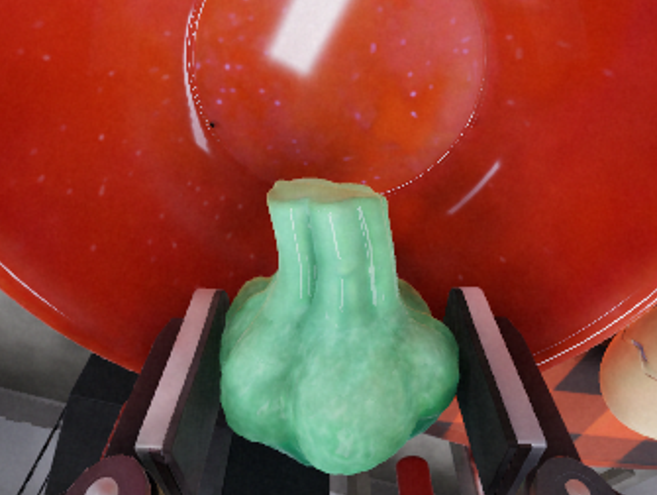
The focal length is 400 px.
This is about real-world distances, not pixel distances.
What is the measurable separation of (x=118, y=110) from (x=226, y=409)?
0.080 metres

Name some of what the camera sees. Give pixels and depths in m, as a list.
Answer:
- egg (646, 417): 0.171 m
- green broccoli (363, 352): 0.081 m

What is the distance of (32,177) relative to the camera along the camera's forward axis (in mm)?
90

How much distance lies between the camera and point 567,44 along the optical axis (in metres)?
0.091

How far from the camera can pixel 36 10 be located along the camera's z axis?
0.074 m

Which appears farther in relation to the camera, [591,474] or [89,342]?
[89,342]

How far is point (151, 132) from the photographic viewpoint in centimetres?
11.3

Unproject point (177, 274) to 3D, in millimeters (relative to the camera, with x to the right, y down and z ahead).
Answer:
(-46, 5, 124)

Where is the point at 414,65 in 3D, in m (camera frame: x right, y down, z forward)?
(0.025, -0.055, 0.107)

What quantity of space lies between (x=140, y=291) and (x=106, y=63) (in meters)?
0.062

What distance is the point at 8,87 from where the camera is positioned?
0.079m

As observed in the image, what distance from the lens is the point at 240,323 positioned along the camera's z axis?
3.64 inches

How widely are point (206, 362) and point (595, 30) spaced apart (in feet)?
0.381

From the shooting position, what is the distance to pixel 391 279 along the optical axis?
0.086 meters

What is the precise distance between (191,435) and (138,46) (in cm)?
9.2

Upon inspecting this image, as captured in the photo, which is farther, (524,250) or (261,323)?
(524,250)

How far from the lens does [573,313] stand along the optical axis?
0.107 meters
